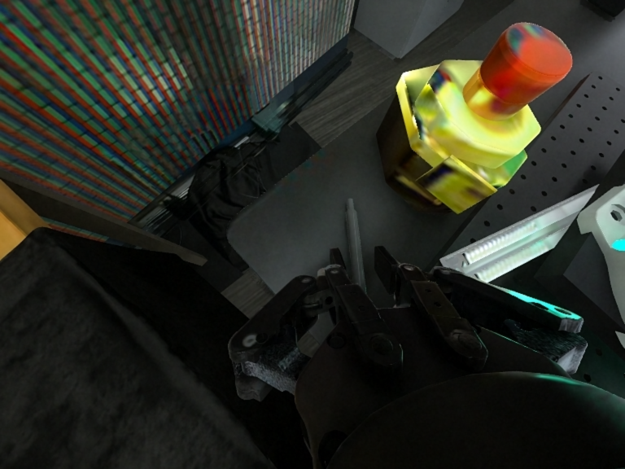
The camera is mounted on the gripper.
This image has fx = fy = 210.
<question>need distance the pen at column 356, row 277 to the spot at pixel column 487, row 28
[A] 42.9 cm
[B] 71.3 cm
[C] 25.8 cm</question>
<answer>[A]</answer>
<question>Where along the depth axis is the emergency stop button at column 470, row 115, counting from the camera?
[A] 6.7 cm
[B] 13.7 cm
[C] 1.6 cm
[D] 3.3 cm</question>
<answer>[B]</answer>
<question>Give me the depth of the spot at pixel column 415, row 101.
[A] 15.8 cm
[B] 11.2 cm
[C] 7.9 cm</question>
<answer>[A]</answer>
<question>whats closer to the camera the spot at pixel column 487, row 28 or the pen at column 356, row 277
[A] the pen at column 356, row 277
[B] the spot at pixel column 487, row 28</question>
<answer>[A]</answer>
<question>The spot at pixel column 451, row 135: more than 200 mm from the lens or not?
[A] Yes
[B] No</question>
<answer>[B]</answer>
